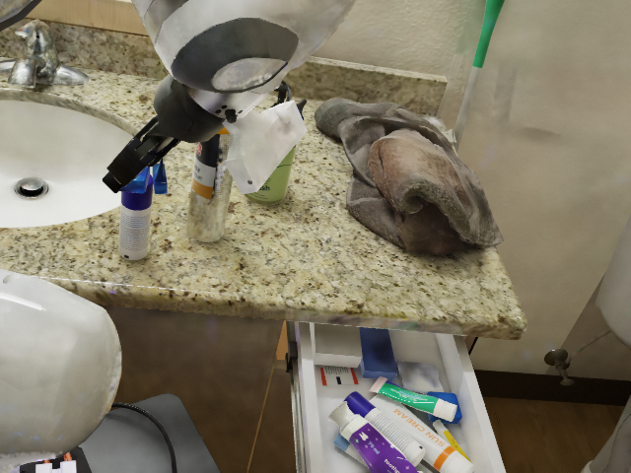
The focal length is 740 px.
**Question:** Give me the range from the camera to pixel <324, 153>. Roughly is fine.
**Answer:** Approx. 1.25 m.

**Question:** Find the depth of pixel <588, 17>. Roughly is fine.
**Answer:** Approx. 1.35 m.

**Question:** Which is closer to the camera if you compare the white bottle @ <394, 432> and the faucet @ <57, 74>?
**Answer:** The white bottle.

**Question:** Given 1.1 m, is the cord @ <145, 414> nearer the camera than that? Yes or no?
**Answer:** Yes.

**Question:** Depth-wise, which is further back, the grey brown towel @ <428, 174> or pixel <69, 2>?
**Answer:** Pixel <69, 2>.

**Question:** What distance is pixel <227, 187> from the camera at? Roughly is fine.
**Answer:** Approx. 0.96 m.

